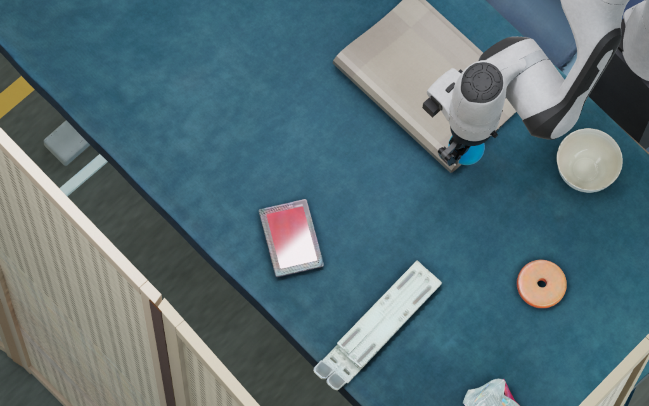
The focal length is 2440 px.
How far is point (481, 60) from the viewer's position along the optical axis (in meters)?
4.016

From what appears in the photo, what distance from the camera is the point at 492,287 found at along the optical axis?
4345 millimetres

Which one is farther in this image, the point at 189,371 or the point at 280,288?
the point at 280,288

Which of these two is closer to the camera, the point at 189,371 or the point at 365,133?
the point at 189,371

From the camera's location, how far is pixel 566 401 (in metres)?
4.282

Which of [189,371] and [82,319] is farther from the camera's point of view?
[82,319]

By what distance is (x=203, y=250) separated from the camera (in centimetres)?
435.2

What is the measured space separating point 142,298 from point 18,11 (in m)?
1.298

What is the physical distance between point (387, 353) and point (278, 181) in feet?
1.219

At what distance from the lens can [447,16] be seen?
14.795ft

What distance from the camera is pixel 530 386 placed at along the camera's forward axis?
4289 millimetres

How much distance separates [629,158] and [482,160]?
10.54 inches

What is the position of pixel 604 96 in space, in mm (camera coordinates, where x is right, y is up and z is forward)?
(537, 205, 4683)

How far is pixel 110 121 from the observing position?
14.515 ft

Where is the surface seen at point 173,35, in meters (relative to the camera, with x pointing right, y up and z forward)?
(-0.277, 0.308, 4.482)

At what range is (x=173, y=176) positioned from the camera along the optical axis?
14.417 feet

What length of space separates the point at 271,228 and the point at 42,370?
77.0 cm
